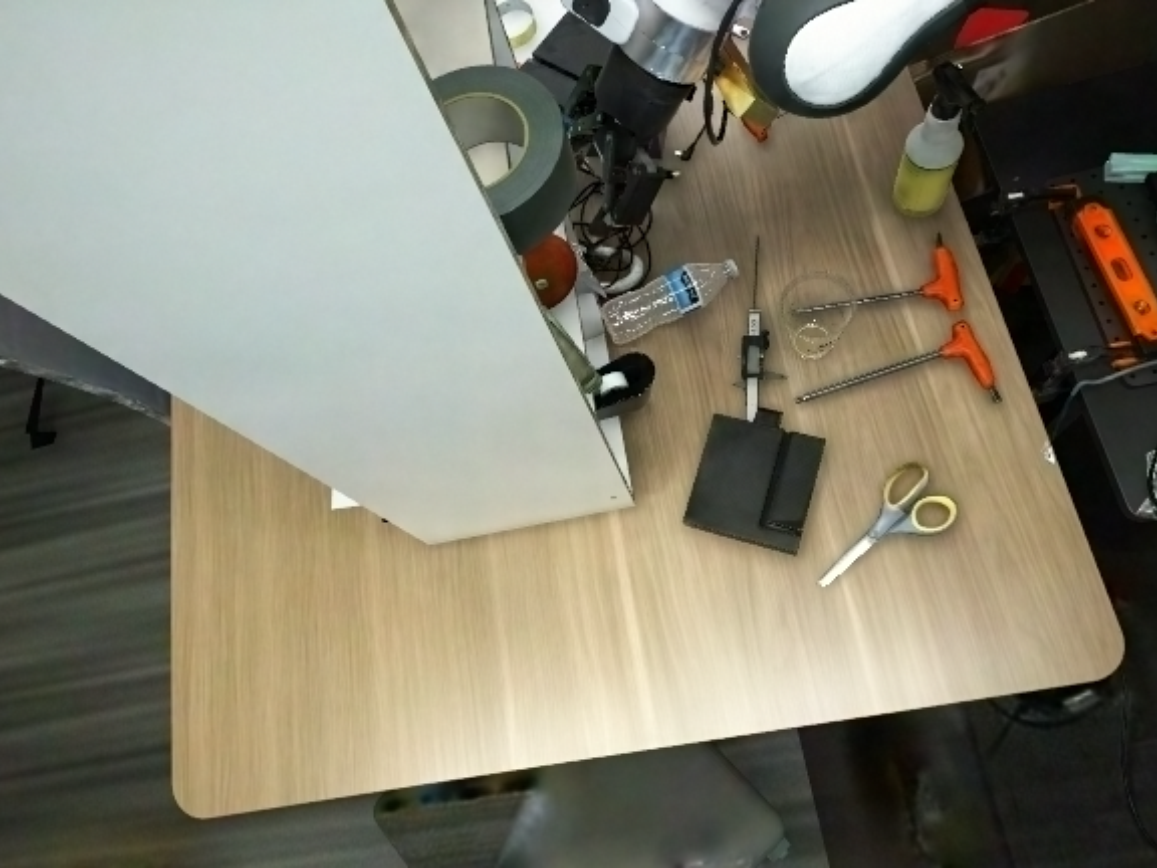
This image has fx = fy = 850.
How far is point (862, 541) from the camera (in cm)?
106.0
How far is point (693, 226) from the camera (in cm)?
126.2
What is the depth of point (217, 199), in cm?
45.3
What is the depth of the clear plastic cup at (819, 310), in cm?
110.2
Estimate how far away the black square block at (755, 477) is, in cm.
116.5
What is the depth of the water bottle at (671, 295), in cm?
119.0
